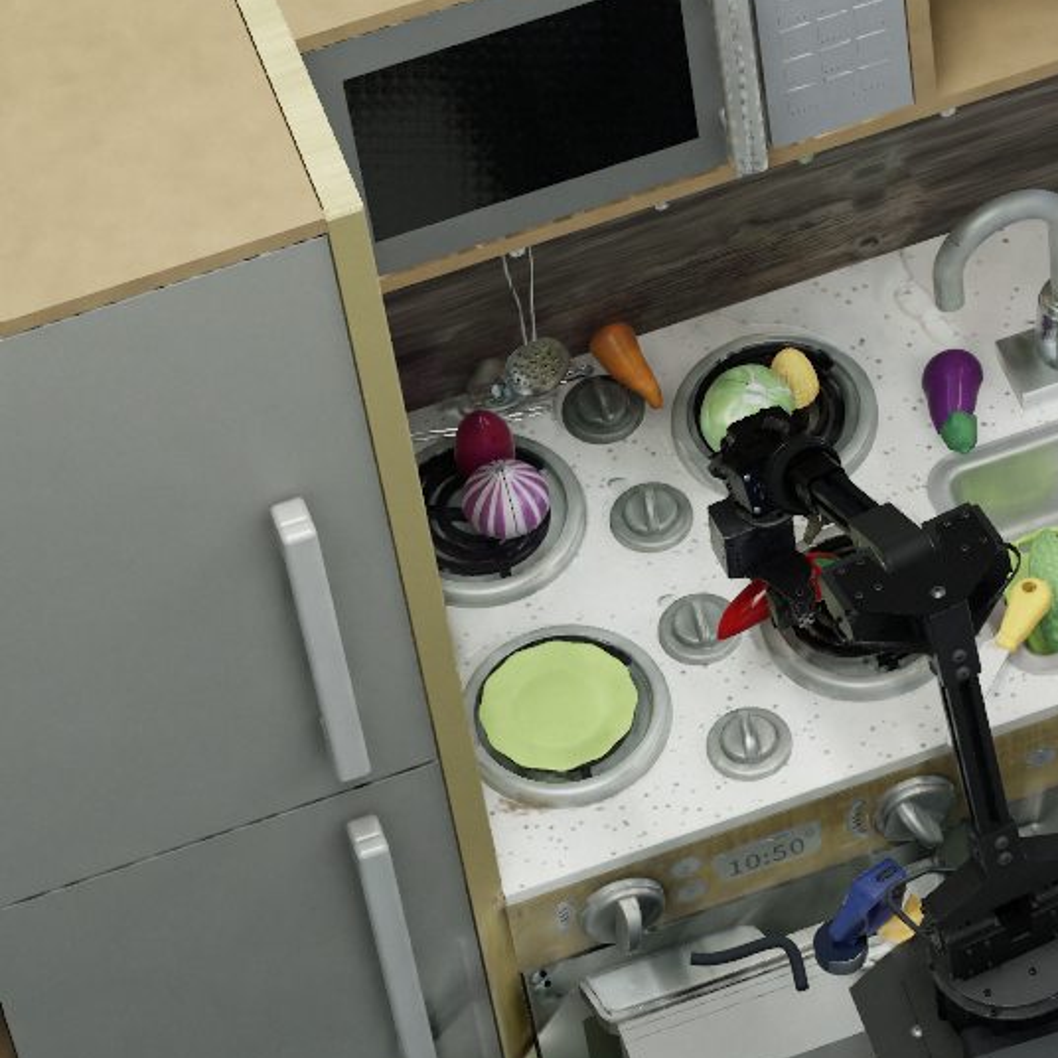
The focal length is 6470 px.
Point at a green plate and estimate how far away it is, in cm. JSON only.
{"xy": [545, 721], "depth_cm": 409.0}
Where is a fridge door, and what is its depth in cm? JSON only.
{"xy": [302, 985], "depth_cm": 404.5}
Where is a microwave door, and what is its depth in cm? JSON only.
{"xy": [537, 133], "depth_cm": 370.1}
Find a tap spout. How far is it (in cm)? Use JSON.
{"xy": [954, 251], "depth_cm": 409.6}
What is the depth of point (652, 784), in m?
4.08
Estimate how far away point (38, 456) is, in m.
3.56
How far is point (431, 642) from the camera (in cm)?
381.2
